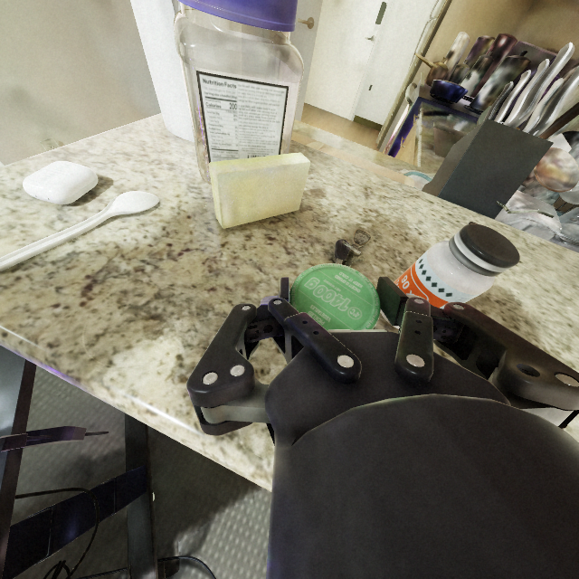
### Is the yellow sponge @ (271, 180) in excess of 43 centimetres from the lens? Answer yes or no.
No.

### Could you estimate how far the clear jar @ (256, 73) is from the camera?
20.1 centimetres.

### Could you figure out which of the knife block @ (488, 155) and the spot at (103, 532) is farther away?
The spot at (103, 532).

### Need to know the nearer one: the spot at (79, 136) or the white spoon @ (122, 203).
The white spoon @ (122, 203).

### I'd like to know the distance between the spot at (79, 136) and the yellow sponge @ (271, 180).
170.6 centimetres.

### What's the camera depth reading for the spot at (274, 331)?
12.3 centimetres.

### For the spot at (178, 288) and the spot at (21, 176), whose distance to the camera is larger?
The spot at (21, 176).

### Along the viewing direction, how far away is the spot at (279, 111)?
23.3 centimetres.

